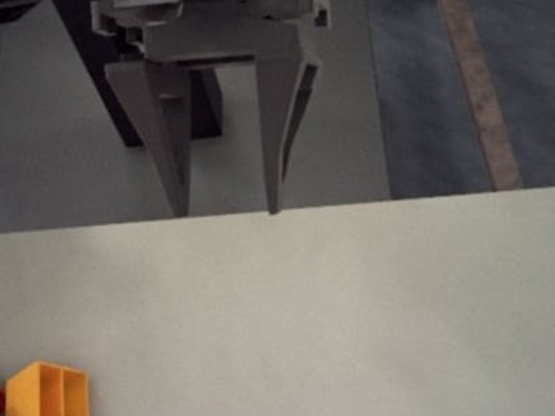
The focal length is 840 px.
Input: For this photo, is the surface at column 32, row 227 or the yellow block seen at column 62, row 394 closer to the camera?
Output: yellow block seen at column 62, row 394
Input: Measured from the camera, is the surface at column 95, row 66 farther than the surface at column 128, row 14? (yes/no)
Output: Yes
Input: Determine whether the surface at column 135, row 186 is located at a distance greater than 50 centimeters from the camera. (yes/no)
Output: Yes
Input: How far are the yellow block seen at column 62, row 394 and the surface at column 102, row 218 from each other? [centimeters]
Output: 75.1
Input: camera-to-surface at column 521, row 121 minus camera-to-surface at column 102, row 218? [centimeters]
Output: 27.6
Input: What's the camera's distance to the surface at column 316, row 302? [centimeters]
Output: 46.7
